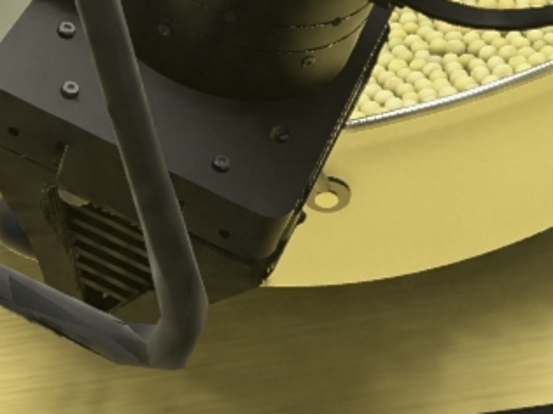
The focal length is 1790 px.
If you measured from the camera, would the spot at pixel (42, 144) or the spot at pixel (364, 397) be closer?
The spot at pixel (42, 144).

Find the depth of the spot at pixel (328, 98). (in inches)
14 inches.

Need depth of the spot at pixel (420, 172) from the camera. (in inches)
18 inches.

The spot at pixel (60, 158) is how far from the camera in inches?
14 inches.

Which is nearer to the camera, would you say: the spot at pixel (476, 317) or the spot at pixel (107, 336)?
The spot at pixel (107, 336).

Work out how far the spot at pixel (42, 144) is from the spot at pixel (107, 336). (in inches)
3 inches.

